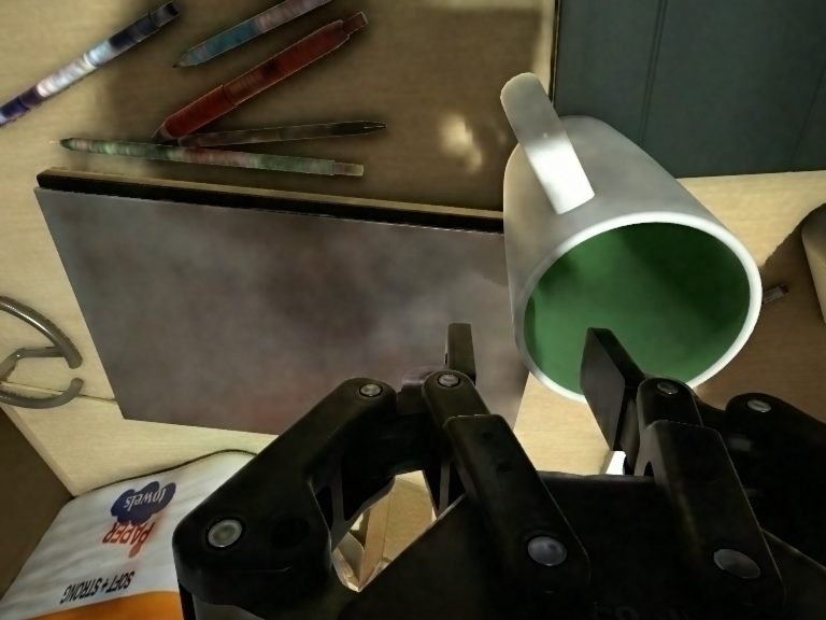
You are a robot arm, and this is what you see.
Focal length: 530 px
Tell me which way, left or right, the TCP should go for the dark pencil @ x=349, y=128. Left.
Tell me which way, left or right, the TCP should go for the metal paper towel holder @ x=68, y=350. Left.
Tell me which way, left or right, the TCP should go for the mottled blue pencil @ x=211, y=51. Left.
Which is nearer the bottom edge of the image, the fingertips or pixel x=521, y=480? Pixel x=521, y=480.
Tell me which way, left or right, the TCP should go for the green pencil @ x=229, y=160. Left.
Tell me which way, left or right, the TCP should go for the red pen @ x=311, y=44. Left.
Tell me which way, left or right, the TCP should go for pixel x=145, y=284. Left.
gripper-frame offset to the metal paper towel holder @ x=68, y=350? Left by 345 mm, then down by 120 mm, then forward by 230 mm.
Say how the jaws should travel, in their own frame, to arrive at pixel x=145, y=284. Left by 241 mm, then down by 46 mm, then forward by 191 mm.
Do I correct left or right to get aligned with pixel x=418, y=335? Left.
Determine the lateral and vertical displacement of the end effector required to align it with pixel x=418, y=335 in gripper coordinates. Left by 44 mm, then down by 84 mm.
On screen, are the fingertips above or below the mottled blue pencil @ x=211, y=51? Below.
